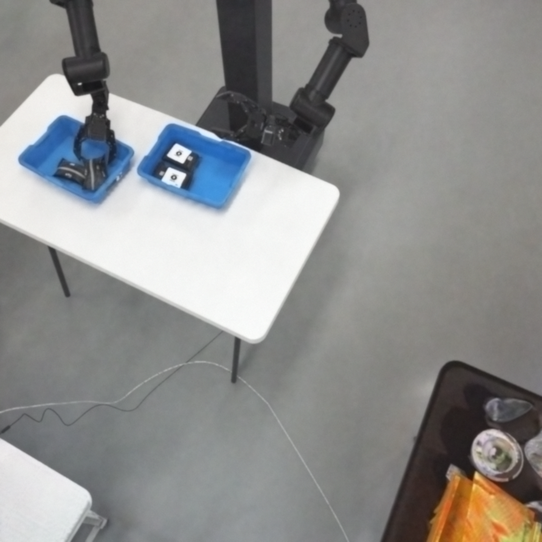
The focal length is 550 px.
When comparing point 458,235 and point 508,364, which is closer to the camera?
point 508,364

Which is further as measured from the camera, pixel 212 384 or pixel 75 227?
pixel 212 384

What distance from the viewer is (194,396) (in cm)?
229.6

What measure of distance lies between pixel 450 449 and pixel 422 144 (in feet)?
6.148

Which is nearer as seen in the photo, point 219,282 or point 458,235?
point 219,282

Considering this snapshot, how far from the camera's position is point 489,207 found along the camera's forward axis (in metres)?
2.745

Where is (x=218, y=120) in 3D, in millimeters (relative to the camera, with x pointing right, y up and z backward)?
(-251, 724, -2647)

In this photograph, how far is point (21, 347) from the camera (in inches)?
93.90

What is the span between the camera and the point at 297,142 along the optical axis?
259.3cm

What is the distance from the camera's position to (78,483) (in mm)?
2136

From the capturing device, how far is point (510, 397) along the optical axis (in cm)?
154.3

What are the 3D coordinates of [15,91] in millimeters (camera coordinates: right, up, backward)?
(-1422, 1000, -3064)

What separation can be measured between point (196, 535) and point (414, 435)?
0.935 metres

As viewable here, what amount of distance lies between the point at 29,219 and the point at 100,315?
0.768 m

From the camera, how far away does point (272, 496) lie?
2.123 meters

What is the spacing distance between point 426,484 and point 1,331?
6.195ft

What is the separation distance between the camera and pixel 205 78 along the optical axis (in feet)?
10.258
